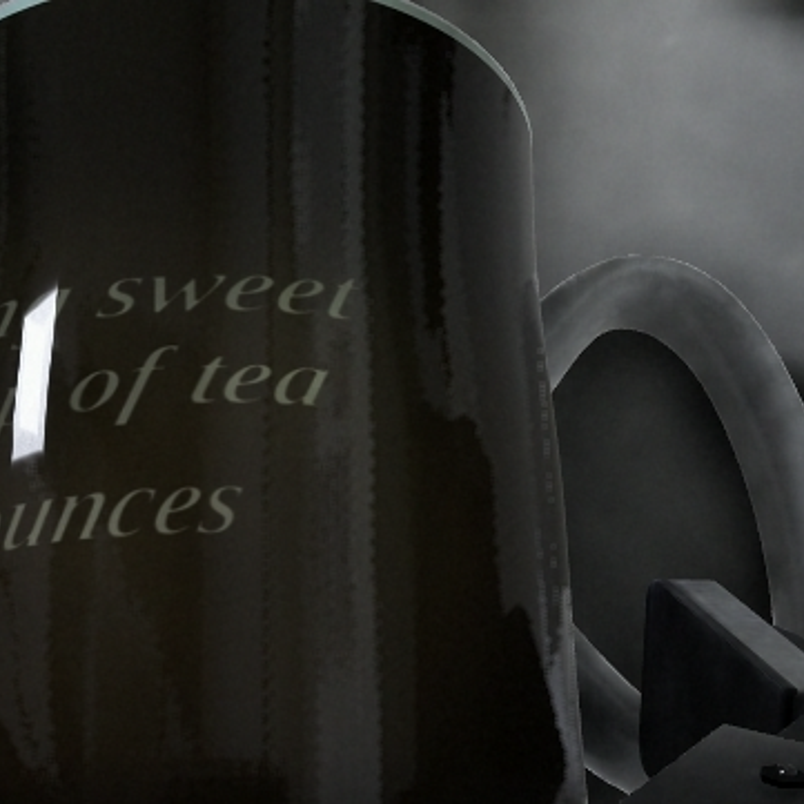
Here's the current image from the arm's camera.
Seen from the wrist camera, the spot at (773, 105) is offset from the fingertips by 8.3 cm right.
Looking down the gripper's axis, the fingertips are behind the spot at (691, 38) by 7.6 cm.
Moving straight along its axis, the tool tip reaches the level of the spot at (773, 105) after 6.4 cm.
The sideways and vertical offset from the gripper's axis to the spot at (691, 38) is 7.3 cm right and 7.6 cm up.
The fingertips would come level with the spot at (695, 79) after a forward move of 7.2 cm.
